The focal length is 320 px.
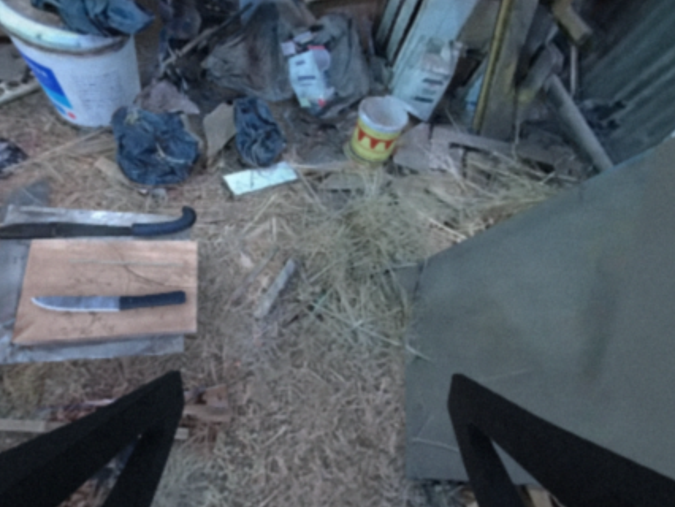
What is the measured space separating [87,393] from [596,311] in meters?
1.011

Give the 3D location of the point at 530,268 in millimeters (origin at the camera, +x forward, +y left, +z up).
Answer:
(685, -389, -31)

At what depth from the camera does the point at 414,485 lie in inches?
29.87

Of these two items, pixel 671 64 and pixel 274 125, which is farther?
pixel 671 64

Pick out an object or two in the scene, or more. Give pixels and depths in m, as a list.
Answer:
- grey slab (2, 312): 0.537 m
- wooden block (64, 273): 0.571 m
- steel knife (72, 303): 0.550 m
- dark plastic bag (137, 133): 0.873 m

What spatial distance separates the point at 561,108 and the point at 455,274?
1198 mm

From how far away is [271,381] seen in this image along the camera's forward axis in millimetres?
786

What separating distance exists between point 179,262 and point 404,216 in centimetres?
66.1

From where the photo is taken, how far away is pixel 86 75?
0.810m

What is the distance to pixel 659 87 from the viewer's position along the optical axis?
4.394 feet

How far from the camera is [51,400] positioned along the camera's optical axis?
2.163 feet

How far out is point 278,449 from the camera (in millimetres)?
723

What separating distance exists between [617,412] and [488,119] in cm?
108.6

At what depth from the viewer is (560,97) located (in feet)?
4.982

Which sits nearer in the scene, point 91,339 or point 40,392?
point 91,339

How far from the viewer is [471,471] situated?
9.5cm

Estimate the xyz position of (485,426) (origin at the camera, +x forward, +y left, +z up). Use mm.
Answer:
(88, -39, -46)

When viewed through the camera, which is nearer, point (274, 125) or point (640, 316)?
point (640, 316)
